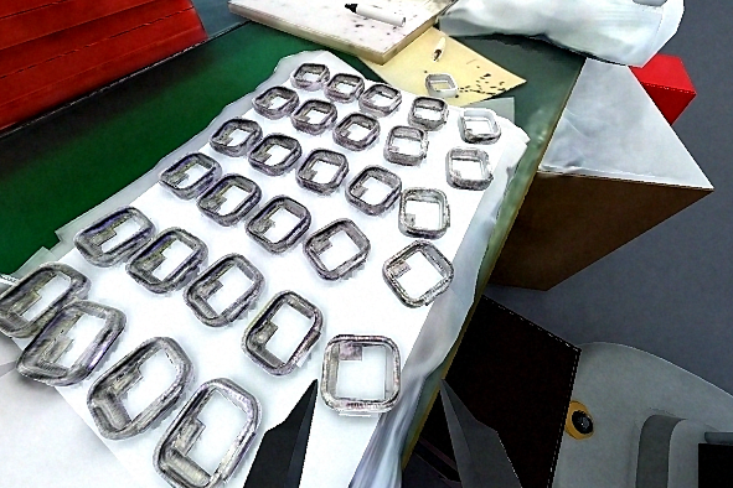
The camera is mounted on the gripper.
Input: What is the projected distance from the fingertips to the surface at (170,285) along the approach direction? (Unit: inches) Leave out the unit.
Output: 2.7
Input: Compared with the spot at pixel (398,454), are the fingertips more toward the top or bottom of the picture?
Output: top
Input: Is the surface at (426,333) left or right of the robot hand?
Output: right
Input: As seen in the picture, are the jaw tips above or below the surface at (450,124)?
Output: below
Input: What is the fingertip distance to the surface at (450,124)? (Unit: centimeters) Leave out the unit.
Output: 28.1
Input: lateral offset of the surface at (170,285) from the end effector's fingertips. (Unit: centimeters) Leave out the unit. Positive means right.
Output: -15.4
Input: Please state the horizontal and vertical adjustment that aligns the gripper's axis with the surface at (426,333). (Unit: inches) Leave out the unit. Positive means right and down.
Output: 1.4, 0.5
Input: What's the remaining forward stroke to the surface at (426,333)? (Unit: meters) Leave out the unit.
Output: 0.055
